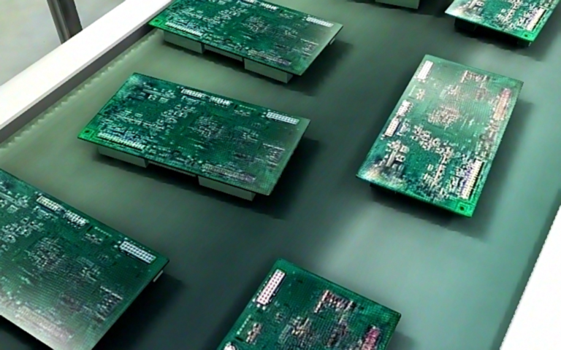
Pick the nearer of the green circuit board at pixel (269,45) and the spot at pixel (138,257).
The spot at pixel (138,257), by the look of it.
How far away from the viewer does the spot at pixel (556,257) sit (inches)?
It's roughly 16.5 inches from the lens.
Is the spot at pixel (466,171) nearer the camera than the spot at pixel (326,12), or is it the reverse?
The spot at pixel (466,171) is closer to the camera.
